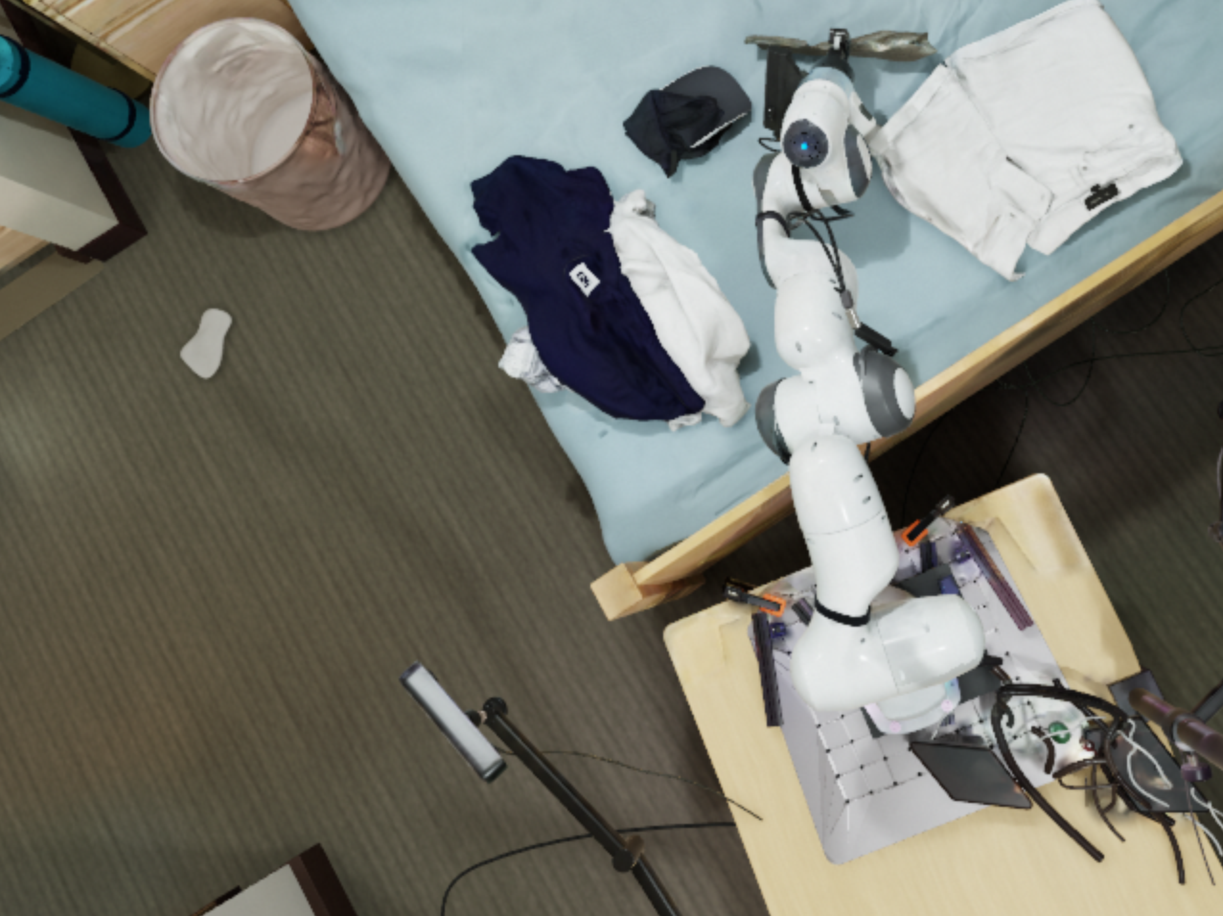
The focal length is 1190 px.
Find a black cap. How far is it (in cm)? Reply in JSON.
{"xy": [704, 117], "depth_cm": 206.3}
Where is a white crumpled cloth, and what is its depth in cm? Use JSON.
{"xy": [702, 315], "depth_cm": 189.3}
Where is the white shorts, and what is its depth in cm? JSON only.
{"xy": [982, 125], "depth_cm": 201.5}
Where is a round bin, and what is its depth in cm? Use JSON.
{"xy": [319, 167], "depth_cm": 270.9}
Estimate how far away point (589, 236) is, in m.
1.98
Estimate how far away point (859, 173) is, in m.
1.75
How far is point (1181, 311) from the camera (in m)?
2.72
